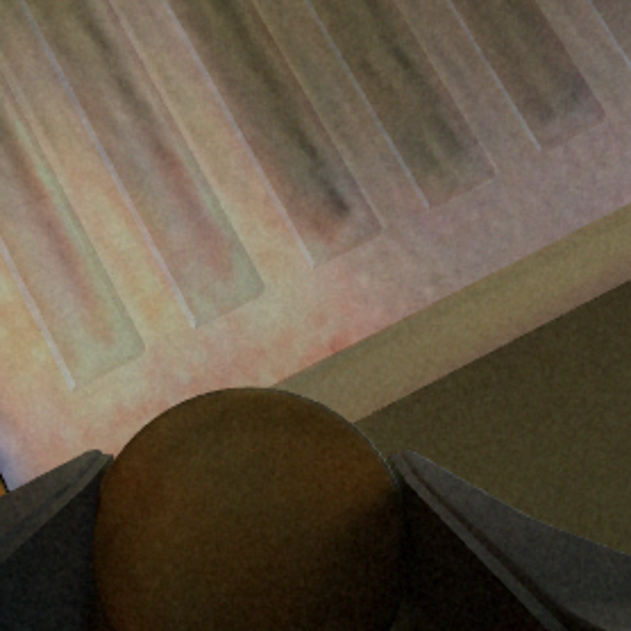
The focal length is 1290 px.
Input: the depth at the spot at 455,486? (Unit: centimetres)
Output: 10.6cm
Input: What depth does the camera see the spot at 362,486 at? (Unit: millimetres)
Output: 114mm
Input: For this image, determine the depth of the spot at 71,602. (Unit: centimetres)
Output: 10.3cm
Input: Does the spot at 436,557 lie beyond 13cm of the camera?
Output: No
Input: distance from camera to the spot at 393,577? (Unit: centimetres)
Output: 11.2cm
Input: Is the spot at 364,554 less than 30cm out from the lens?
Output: Yes
